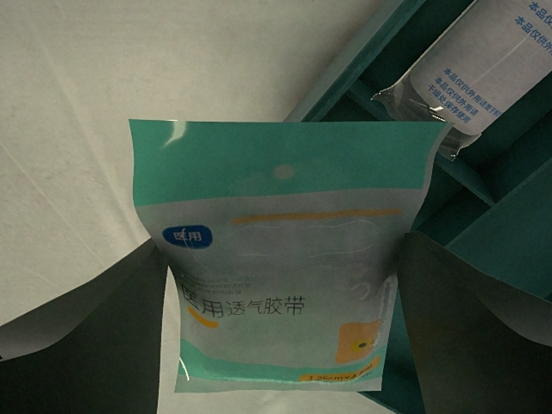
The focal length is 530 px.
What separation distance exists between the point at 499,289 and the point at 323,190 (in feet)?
0.16

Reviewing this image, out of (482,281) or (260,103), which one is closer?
(482,281)

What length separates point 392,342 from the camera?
0.869ft

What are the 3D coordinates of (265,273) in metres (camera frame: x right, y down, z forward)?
(-0.003, 0.018, 0.139)

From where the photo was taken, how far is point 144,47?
19.0 centimetres

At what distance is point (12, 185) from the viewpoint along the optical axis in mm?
225

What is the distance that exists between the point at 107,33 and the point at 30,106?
0.148 feet

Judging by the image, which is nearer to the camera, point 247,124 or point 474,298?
point 474,298

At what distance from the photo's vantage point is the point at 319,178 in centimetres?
12.9

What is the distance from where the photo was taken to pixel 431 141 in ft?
0.40

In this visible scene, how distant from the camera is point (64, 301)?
0.331 ft

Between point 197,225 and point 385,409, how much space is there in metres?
0.21

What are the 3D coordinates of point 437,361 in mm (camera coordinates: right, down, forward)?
(36, 35, 118)

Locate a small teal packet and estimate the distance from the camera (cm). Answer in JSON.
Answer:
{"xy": [321, 254], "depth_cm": 13.8}

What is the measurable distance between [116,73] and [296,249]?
106mm

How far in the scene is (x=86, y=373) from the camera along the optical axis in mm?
92

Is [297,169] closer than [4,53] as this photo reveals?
Yes

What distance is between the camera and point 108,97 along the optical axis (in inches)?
7.93
